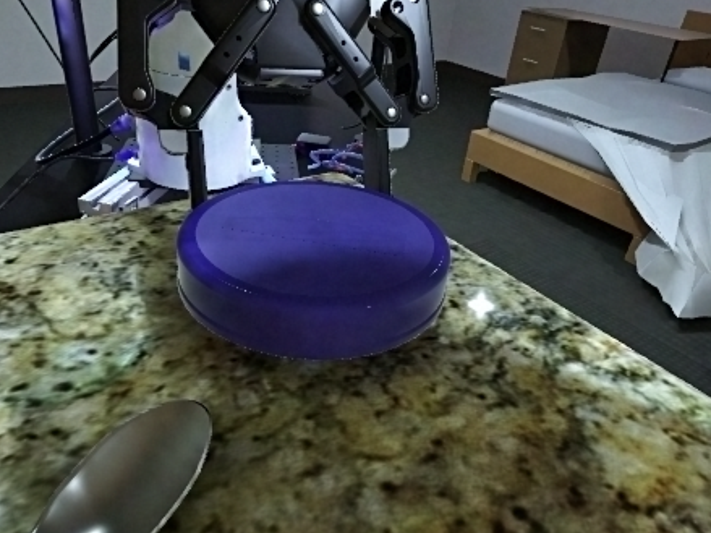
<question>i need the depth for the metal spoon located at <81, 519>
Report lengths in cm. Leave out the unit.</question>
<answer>14</answer>
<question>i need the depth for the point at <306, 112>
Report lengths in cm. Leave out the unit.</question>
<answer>129</answer>
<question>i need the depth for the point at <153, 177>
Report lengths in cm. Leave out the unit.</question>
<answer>72</answer>
